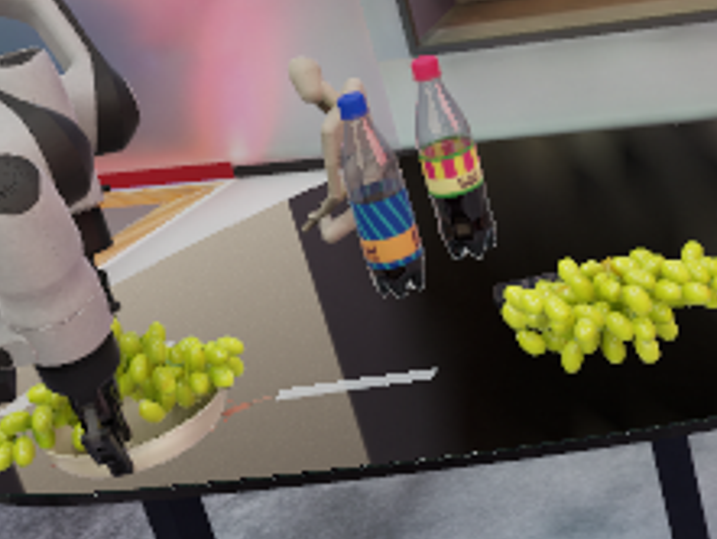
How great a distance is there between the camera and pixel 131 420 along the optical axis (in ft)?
5.501

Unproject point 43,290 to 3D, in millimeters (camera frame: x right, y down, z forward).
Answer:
(-261, 17, 1355)

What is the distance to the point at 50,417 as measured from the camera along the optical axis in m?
1.574

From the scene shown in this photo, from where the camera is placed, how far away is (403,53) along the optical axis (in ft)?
10.455

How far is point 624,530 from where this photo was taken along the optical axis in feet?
6.288

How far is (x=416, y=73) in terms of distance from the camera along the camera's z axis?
1.746 meters

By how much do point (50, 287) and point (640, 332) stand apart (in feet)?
1.747

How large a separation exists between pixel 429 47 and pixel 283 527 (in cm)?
130.6

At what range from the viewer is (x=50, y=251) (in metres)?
1.338

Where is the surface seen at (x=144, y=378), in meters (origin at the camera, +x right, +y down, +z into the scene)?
(-0.211, 0.107, 1.602)

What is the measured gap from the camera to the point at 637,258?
152.5 centimetres

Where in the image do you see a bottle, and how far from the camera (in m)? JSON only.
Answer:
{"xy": [442, 112], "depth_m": 1.752}

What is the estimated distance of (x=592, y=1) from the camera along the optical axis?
315.3 cm
